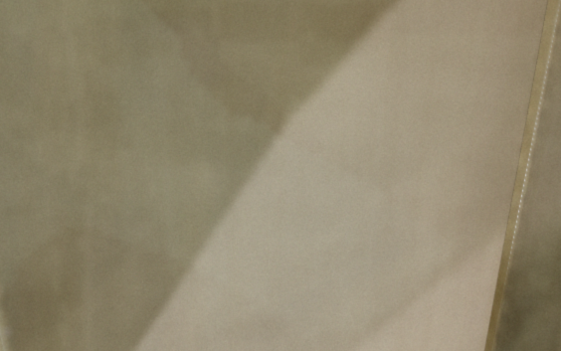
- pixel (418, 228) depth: 14.6 cm
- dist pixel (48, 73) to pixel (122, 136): 1.3 cm
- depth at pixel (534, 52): 14.2 cm
